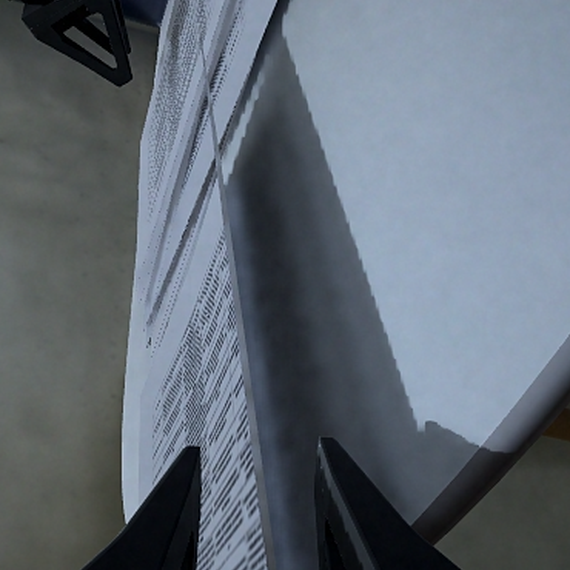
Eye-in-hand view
As the crow flies, the printed sheet at (157, 159) to the spot at pixel (413, 279) is 37.6 centimetres.
As the crow flies, the spot at pixel (561, 13) to the spot at pixel (133, 506) is 43.4 centimetres.
As the crow flies, the spot at pixel (493, 117) to the spot at pixel (201, 177) is 23.9 centimetres.
As the crow flies, the spot at pixel (447, 99) to the spot at pixel (513, 137) is 2.5 centimetres.
The depth at the printed sheet at (157, 159) is 46.6 centimetres.
The depth at the spot at pixel (413, 279) is 13.4 centimetres.
The spot at pixel (561, 13) is at a depth of 10.2 centimetres.
Comparing the spot at pixel (133, 506) with the spot at pixel (493, 117), the nearer to the camera is the spot at pixel (493, 117).
